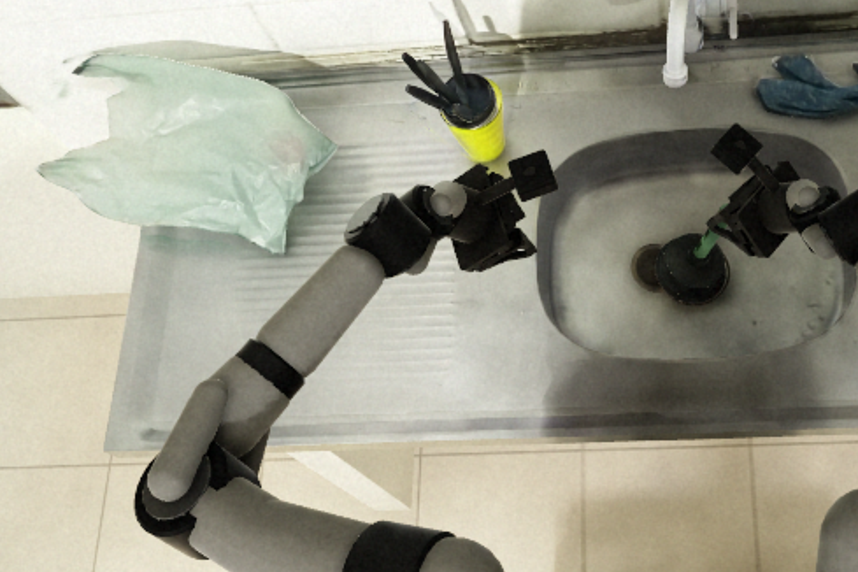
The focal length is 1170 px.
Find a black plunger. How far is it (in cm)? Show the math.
Pixel: (686, 271)
Opposite edges: (682, 235), (699, 303)
Apparent span = √((699 - 682)² + (303 - 235)²) = 70 px
Physical span ≈ 9.3 cm
Distance from the camera = focal length · physical span / apparent span = 1170 · 9.3 / 70 = 155.4 cm
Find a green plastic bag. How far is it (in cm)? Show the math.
Pixel: (164, 128)
Opposite edges: (170, 226), (206, 66)
Apparent span = √((206 - 170)² + (226 - 66)²) = 164 px
Physical span ≈ 21.2 cm
Distance from the camera = focal length · physical span / apparent span = 1170 · 21.2 / 164 = 151.2 cm
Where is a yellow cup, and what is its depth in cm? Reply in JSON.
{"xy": [474, 144], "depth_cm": 147.2}
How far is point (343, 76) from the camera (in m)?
1.586
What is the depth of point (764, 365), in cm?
138.3
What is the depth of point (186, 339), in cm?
148.5
